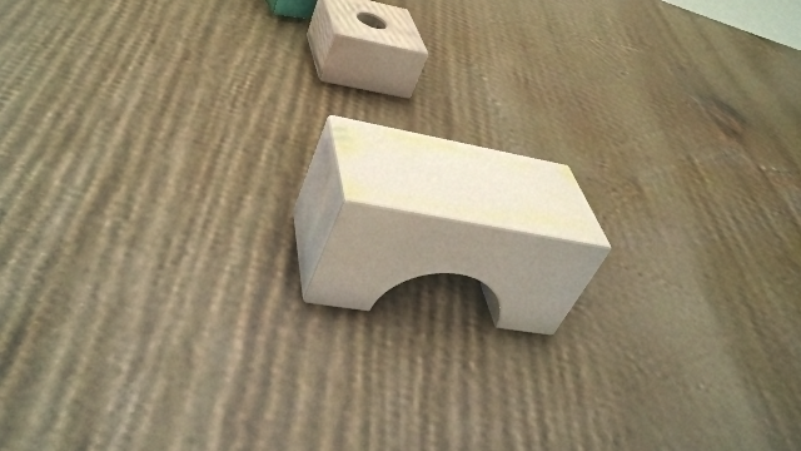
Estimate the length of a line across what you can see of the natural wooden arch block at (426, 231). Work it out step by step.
Real size ≈ 6.9 cm
Opposite edges: (295, 203), (597, 268)
Size in pixels = sqrt((597 - 295)^2 + (268 - 203)^2) = 309 px
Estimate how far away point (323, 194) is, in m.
0.176
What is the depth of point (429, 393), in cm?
17.1
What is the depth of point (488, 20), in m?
0.342
